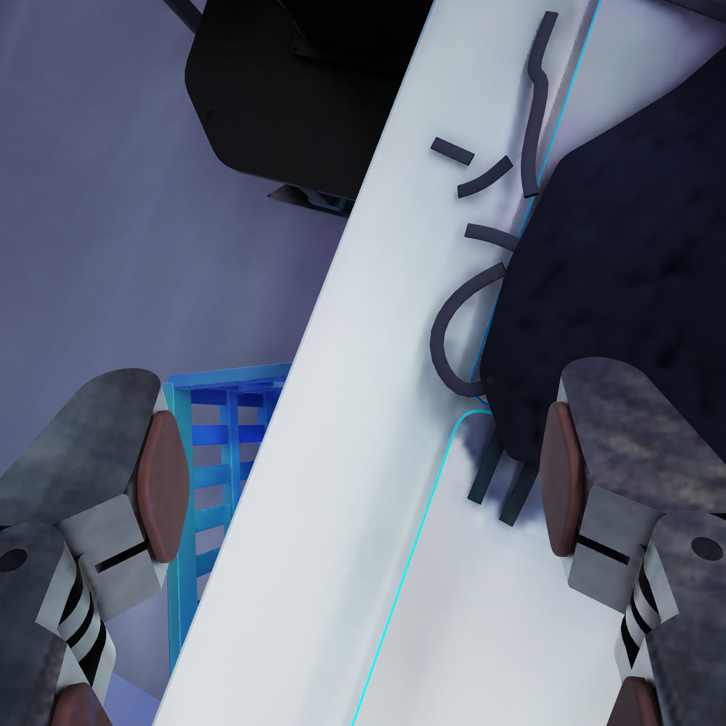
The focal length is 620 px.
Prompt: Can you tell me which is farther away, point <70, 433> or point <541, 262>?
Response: point <541, 262>

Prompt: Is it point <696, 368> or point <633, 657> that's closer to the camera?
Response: point <633, 657>

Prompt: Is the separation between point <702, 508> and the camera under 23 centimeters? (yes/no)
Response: yes

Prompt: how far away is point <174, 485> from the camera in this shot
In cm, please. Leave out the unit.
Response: 15.1

